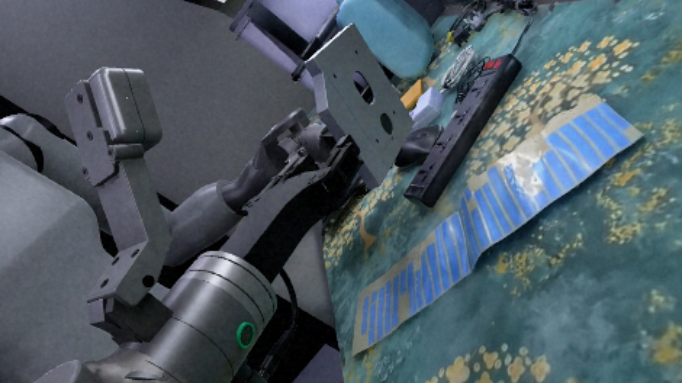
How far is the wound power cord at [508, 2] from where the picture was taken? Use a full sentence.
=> In this image, the depth of the wound power cord at [508, 2] is roughly 745 millimeters.
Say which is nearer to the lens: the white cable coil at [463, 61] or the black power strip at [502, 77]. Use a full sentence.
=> In this photo, of the white cable coil at [463, 61] and the black power strip at [502, 77], the one closer to the camera is the black power strip.
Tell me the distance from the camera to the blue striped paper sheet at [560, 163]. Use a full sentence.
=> The blue striped paper sheet at [560, 163] has a depth from the camera of 427 millimeters.
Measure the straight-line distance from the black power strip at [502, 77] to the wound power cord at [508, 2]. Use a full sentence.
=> As the crow flies, the black power strip at [502, 77] to the wound power cord at [508, 2] is 209 millimeters.
